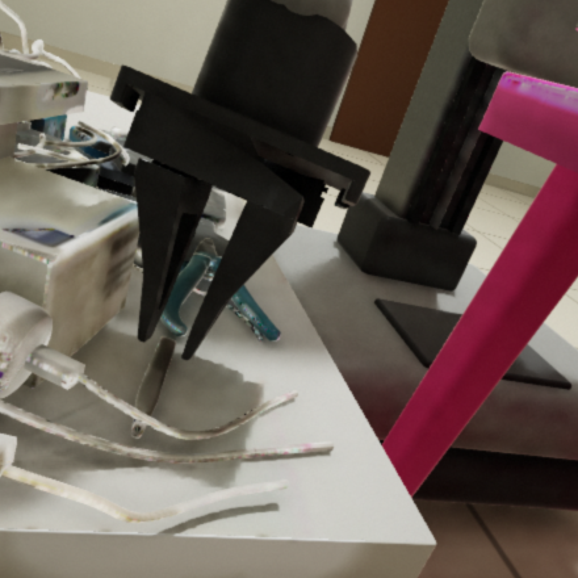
Let me check the distance from the spot at pixel (347, 432) to the spot at pixel (93, 296). Use cm. Tell me briefly.
approx 12.7 cm
Check: the spot at pixel (80, 480) nearer than 40 cm to camera?
Yes
How far is the spot at pixel (423, 367) from where the picture was taken, in cm? Tell me briefly.
Roughly 62.9 cm from the viewpoint.
Answer this for the image: the spot at pixel (93, 296) closer to the camera than the spot at pixel (34, 237)?
No
Measure how far the spot at pixel (80, 480) and the spot at pixel (271, 537) are from each other. Use cm. Tell me briefly.
It's about 6.6 cm.
The spot at pixel (271, 537) or the spot at pixel (347, 432), farther from camera? Tell me briefly.
The spot at pixel (347, 432) is further away.
Need depth of the spot at pixel (428, 118) from the camera. Use cm. Tell me briefly.
About 80.8 cm.
